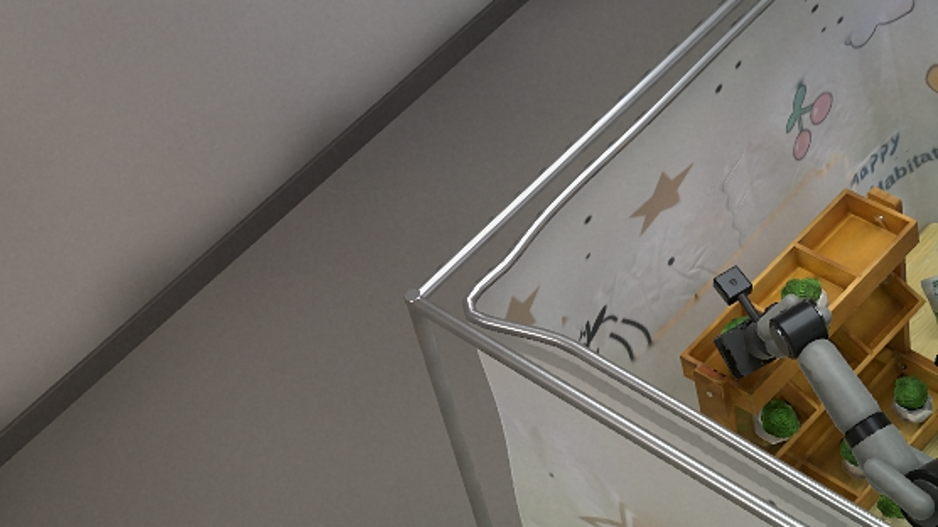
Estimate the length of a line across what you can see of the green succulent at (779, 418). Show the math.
Real span: about 6.7 cm
Endpoints: (759, 437), (792, 407)
Span in pixels = sqrt((792 - 759)^2 + (437 - 407)^2) = 45 px
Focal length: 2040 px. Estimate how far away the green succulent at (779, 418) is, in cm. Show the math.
Distance = focal length * real span / span in pixels = 2040 * 6.7 / 45 = 303.7 cm
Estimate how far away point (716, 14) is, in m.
2.91
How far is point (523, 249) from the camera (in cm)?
269.2
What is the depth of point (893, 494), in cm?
261.6
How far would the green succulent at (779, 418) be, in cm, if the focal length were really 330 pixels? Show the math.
Distance = focal length * real span / span in pixels = 330 * 6.7 / 45 = 49.1 cm
